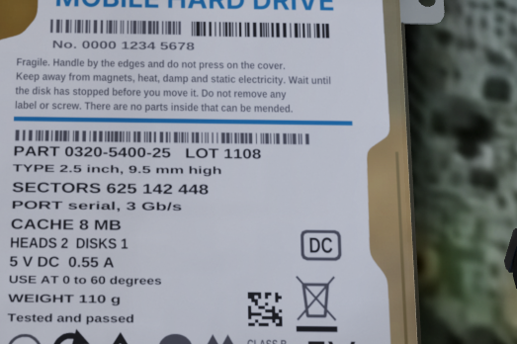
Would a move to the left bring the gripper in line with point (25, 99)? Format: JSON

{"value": true}

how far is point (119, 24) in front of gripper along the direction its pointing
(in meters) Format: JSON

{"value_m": 0.039}

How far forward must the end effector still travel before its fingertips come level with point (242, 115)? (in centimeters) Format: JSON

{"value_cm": 2.9}

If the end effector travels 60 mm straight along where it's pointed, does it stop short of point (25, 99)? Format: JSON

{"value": false}

